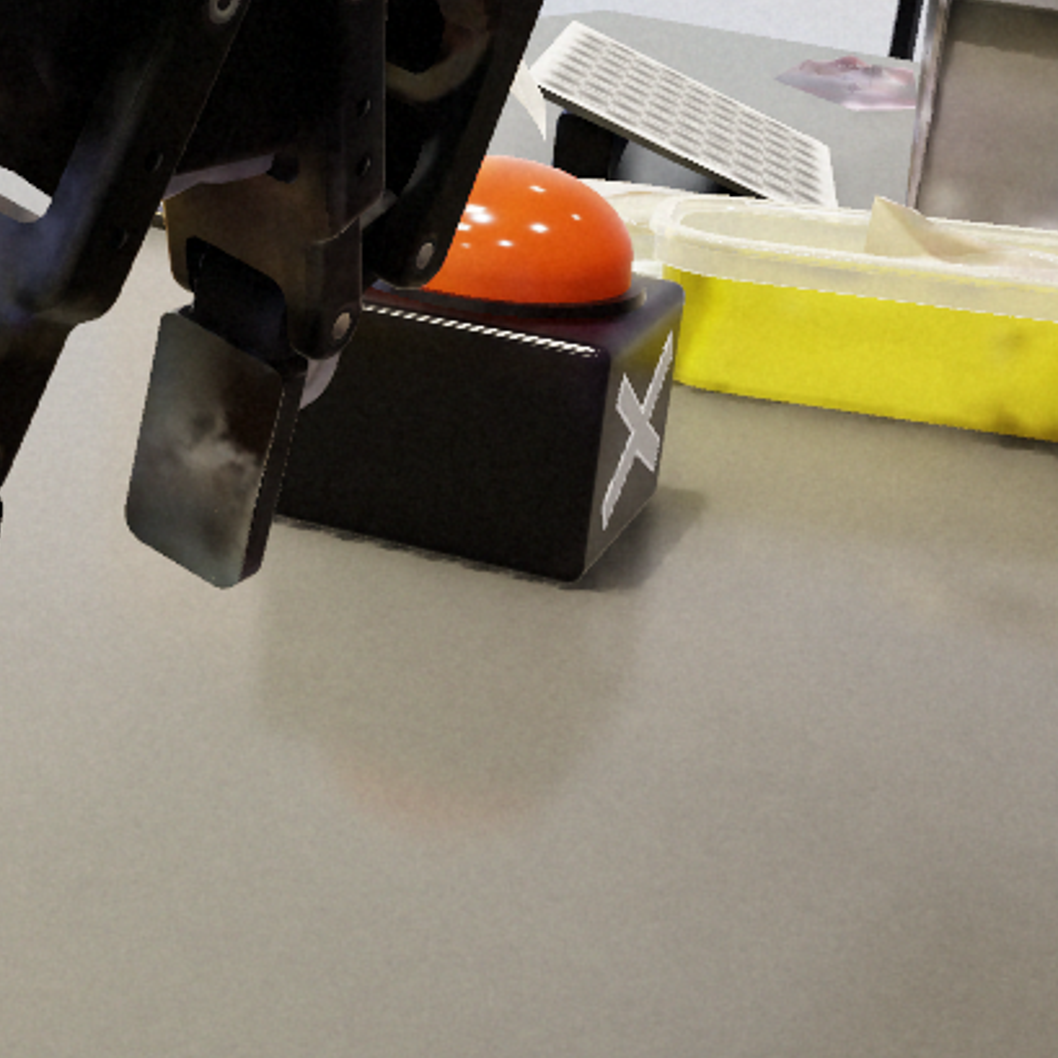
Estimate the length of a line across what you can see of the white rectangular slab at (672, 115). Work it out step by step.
Real span ~ 20.0 cm
Edges: (543, 52), (835, 195)
Span in pixels = sqrt((835 - 543)**2 + (195 - 52)**2) = 325 px
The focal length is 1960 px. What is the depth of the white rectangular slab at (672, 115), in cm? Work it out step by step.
Depth = focal length * real span / span in pixels = 1960 * 20.0 / 325 = 120.6 cm
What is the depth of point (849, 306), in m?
0.786
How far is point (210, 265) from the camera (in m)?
0.270
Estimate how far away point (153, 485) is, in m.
0.288
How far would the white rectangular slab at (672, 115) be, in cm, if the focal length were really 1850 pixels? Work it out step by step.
Depth = focal length * real span / span in pixels = 1850 * 20.0 / 325 = 113.8 cm
